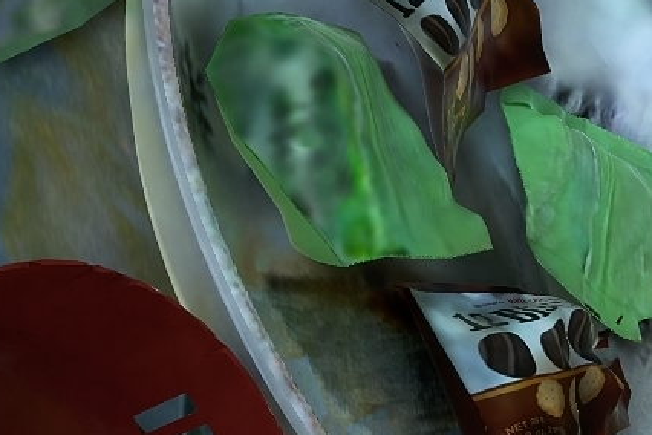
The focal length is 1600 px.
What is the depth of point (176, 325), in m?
0.370
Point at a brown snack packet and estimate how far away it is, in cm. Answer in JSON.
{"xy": [507, 414], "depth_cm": 50.4}
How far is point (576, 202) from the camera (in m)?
0.577
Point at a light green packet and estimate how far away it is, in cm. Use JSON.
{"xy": [617, 253], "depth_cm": 58.9}
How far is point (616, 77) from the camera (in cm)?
64.7
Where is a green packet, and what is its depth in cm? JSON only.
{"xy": [366, 196], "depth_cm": 48.4}
